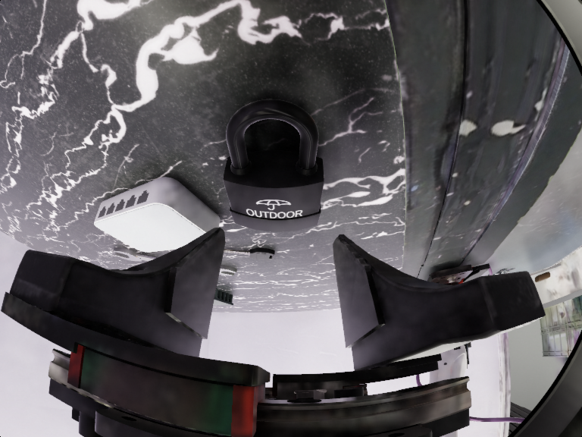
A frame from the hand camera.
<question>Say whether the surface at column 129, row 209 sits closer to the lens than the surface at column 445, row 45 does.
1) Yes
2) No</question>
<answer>2</answer>
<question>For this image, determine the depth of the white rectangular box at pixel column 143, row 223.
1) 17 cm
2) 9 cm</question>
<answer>1</answer>
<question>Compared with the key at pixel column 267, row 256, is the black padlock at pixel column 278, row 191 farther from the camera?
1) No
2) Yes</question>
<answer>1</answer>
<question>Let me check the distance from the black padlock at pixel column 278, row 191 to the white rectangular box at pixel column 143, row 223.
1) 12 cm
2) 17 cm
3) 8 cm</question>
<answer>1</answer>
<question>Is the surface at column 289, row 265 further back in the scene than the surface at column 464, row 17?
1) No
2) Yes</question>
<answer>2</answer>
